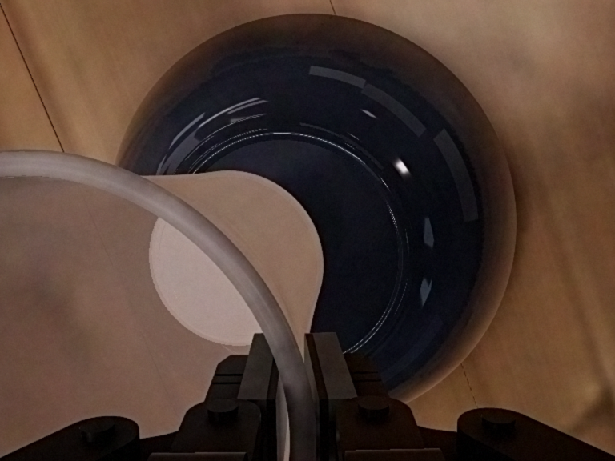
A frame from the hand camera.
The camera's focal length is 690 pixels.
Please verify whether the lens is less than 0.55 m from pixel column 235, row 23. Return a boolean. true
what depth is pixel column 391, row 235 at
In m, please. 0.276 m
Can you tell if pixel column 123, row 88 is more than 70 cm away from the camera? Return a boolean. false
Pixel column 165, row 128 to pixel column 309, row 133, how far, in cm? 6.4 cm
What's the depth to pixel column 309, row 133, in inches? 10.7 in
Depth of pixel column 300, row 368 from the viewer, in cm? 12.3 cm
